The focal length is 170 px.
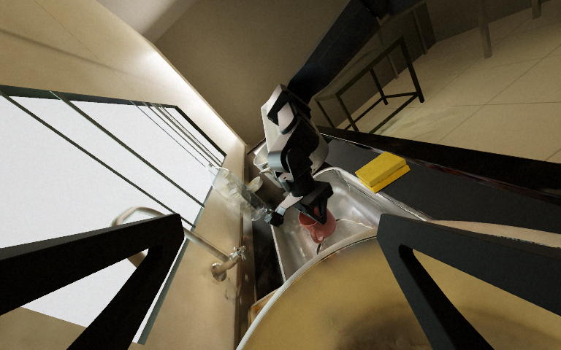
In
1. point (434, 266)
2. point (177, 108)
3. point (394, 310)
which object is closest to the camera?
point (434, 266)

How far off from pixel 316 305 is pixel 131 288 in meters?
0.244

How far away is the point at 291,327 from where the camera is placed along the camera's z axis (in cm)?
22.1

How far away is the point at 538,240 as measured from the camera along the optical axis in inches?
4.32

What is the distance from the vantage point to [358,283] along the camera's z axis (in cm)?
22.6

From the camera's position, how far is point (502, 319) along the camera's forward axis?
18.7 centimetres

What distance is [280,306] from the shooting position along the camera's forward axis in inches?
8.23

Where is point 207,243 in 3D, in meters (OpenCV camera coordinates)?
(-0.183, 0.172, 0.417)

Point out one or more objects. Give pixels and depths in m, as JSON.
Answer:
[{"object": "pink mug", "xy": [312, 225], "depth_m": 0.390}, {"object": "yellow sponge", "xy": [369, 176], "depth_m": 0.469}, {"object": "clear plastic bottle", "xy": [250, 209], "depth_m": 0.738}, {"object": "metal water tap", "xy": [215, 269], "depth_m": 0.443}]

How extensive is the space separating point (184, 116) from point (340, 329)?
143.1 cm

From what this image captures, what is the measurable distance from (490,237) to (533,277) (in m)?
0.011

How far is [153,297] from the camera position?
0.204ft

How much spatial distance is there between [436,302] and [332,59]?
0.470 metres

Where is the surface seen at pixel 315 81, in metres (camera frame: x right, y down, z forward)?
(0.099, -0.262, 0.467)

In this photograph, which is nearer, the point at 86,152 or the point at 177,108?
the point at 86,152

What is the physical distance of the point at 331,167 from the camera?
0.695 m

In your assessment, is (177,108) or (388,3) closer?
(388,3)

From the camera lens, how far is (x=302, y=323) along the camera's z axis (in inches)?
8.95
